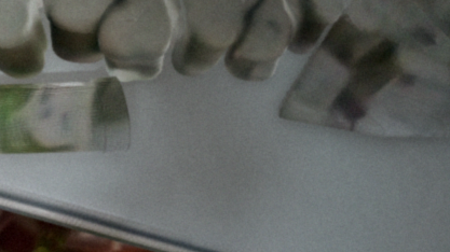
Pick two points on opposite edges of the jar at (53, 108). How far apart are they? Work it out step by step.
Actual span ≈ 4.7 cm
Edge pixels: (52, 83), (57, 152)
Apparent span = sqrt((57 - 52)^2 + (152 - 83)^2) = 69 px
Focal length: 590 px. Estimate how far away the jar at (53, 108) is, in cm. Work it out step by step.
Depth = focal length * actual span / apparent span = 590 * 4.7 / 69 = 40.2 cm
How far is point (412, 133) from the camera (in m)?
0.468
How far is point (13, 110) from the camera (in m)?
0.380
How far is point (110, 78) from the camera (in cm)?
40.9
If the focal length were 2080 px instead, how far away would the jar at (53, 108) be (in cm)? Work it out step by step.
Depth = focal length * actual span / apparent span = 2080 * 4.7 / 69 = 141.7 cm
